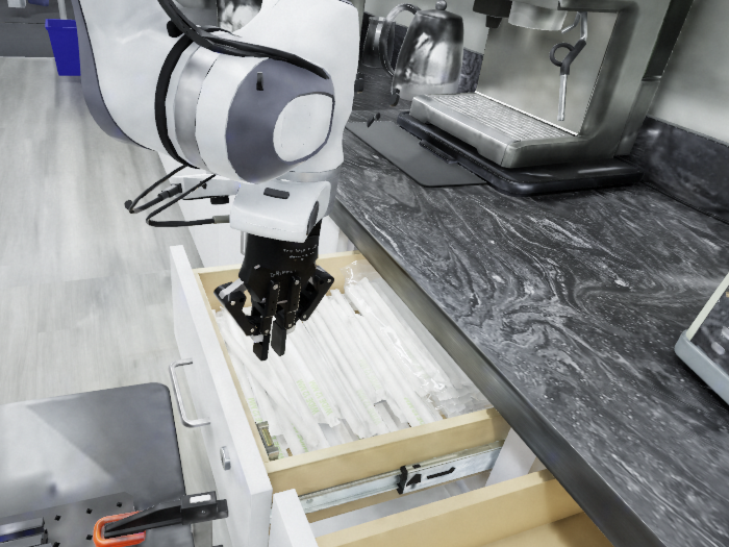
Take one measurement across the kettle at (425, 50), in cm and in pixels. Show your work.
Physical size: about 20.7 cm
Opposite edges: (379, 55), (463, 47)
Size in the image = sqrt((463 - 379)^2 + (55 - 47)^2) = 84 px
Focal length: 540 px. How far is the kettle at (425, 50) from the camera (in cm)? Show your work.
Distance = focal length * physical size / size in the image = 540 * 20.7 / 84 = 133.1 cm
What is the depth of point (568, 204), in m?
0.857
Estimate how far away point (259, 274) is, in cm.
52.4
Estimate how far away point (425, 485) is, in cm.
56.4
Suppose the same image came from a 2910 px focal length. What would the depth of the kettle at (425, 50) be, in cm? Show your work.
Distance = focal length * physical size / size in the image = 2910 * 20.7 / 84 = 717.1 cm
